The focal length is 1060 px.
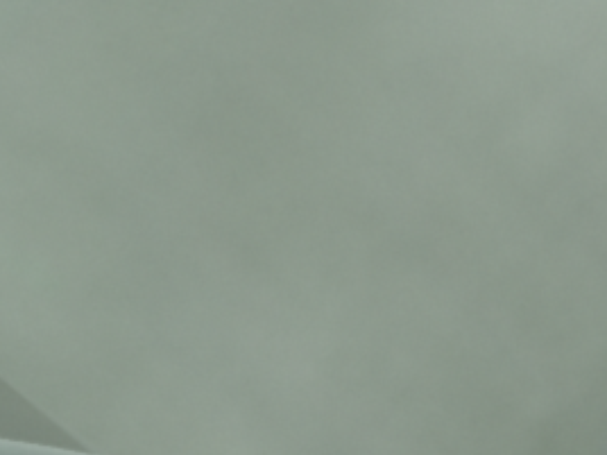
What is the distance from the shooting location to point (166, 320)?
33.1 cm

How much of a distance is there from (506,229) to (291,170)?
0.071 metres

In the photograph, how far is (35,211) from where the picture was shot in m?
0.346

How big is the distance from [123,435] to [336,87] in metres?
0.131

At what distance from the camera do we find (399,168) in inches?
13.48

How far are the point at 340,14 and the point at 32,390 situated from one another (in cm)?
15.8

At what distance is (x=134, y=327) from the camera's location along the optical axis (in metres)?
0.331

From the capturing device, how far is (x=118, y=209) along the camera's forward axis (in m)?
0.345

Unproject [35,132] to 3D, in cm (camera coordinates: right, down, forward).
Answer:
(-8.7, -3.0, 35.6)

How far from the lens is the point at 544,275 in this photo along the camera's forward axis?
327mm

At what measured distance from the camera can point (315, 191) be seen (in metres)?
0.342

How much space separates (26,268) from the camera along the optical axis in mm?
340

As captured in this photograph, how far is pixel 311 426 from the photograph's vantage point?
1.037 ft

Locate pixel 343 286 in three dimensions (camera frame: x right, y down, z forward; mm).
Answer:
(12, 18, 330)

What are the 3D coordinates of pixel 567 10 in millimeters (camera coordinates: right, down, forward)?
(88, -72, 357)
